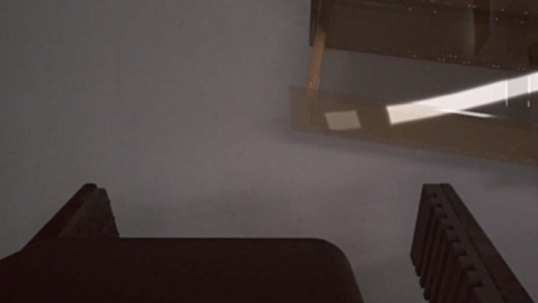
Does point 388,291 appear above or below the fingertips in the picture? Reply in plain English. Point 388,291 appears below the fingertips in the picture.
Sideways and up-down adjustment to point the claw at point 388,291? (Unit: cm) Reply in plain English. 4.3 cm to the right and 5.7 cm down in the tool frame.
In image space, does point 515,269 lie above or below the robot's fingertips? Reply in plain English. Point 515,269 appears below the robot's fingertips in the photo.
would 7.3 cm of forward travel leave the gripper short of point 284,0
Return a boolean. true
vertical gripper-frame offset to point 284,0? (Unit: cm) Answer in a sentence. It's 3.4 cm up.
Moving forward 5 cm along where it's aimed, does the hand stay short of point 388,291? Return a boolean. false
